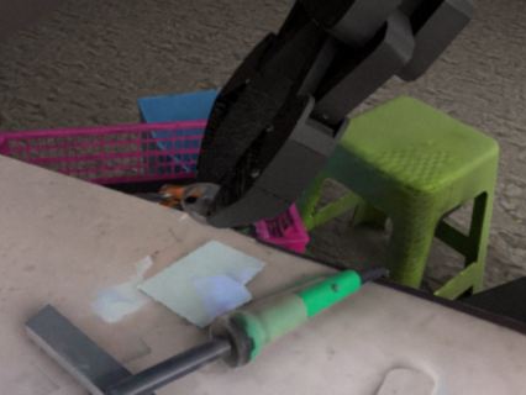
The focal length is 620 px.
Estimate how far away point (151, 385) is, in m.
0.324
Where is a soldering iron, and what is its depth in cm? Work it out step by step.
Position in the image: (264, 326)
Edge pixels: (231, 311), (259, 354)
Apparent size = sqrt((259 - 231)^2 + (354 - 311)^2) = 51 px
Actual size: about 2.8 cm
Distance = focal length * actual size / apparent size = 620 * 2.8 / 51 = 34.0 cm
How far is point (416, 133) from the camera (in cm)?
119.1
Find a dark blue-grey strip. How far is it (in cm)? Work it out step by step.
Position in the image: (72, 346)
Edge pixels: (63, 367), (88, 337)
Apparent size = sqrt((88 - 63)^2 + (367 - 337)^2) = 39 px
Actual size: about 2.2 cm
Distance = focal length * actual size / apparent size = 620 * 2.2 / 39 = 35.0 cm
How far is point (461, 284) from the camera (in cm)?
131.6
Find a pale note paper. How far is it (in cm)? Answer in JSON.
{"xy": [200, 299], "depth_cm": 39.6}
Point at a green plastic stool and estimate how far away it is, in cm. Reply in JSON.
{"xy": [387, 167], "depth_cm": 110.6}
